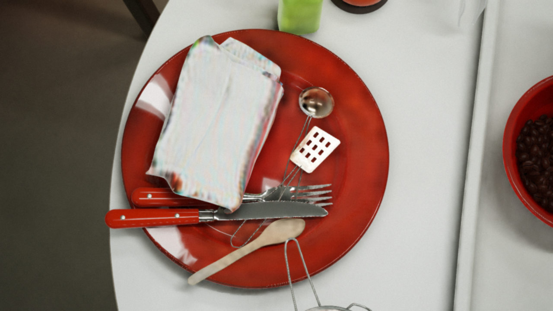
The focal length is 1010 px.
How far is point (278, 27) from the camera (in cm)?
103.1
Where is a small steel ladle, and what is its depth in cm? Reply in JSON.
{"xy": [312, 103], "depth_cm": 100.3}
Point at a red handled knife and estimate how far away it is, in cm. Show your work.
Location: (259, 207)
Edge pixels: (104, 219), (323, 207)
Span in pixels = √((323 − 104)² + (219 − 207)²) = 219 px
Physical span ≈ 20.7 cm
Depth = focal length × physical span ÷ span in pixels = 1010 × 20.7 ÷ 219 = 95.5 cm
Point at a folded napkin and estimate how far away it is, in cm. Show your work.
Location: (204, 104)
Edge pixels: (171, 102), (265, 139)
Span in pixels = √((265 − 171)² + (139 − 102)²) = 101 px
Physical span ≈ 9.7 cm
Depth = focal length × physical span ÷ span in pixels = 1010 × 9.7 ÷ 101 = 97.0 cm
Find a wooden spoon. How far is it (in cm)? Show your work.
Location: (295, 226)
Edge pixels: (204, 267), (304, 220)
Span in pixels = √((304 − 204)² + (267 − 220)²) = 110 px
Physical span ≈ 10.7 cm
Depth = focal length × physical span ÷ span in pixels = 1010 × 10.7 ÷ 110 = 98.2 cm
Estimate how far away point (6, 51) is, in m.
1.791
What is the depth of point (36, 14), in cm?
181.1
